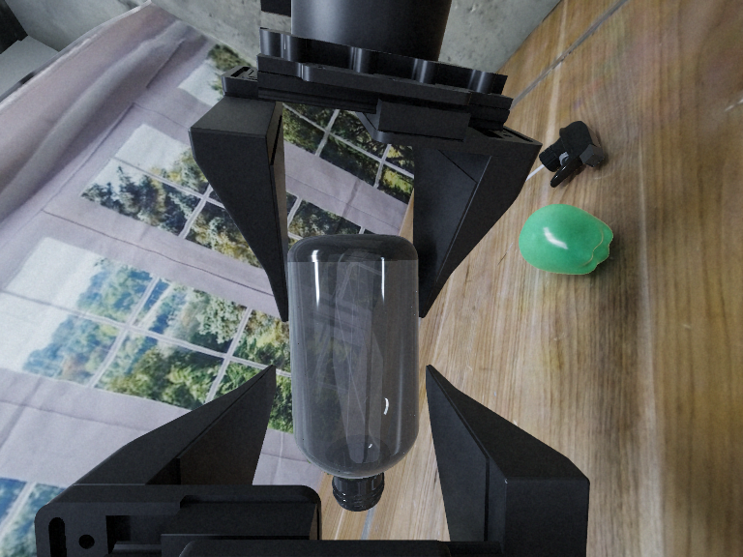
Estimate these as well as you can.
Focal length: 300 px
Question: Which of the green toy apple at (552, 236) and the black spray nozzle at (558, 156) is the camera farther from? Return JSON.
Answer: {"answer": "black spray nozzle"}

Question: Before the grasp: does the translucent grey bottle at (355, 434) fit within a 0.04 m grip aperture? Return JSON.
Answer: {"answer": false}

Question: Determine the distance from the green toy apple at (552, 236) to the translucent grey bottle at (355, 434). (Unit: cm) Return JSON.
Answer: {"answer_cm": 25.9}

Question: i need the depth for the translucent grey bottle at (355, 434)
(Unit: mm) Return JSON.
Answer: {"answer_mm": 122}

